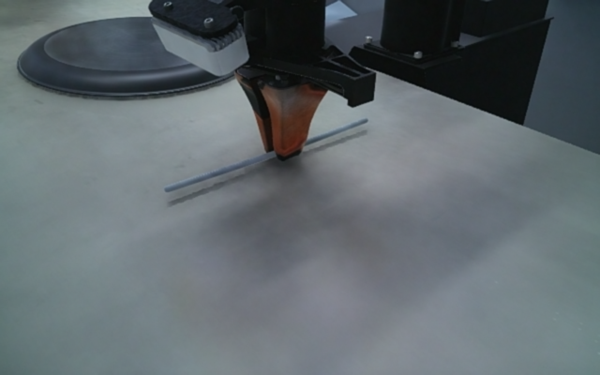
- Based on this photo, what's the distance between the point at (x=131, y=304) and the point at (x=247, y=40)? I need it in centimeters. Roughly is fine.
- 18 cm
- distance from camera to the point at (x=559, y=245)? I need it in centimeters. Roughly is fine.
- 37 cm
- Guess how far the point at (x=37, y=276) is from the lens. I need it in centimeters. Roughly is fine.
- 33 cm
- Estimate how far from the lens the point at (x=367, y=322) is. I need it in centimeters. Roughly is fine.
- 30 cm
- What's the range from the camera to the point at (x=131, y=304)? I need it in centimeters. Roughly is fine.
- 31 cm
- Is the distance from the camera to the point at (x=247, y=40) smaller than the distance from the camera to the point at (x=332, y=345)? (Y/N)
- N
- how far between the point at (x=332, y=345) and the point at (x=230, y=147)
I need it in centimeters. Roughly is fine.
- 23 cm
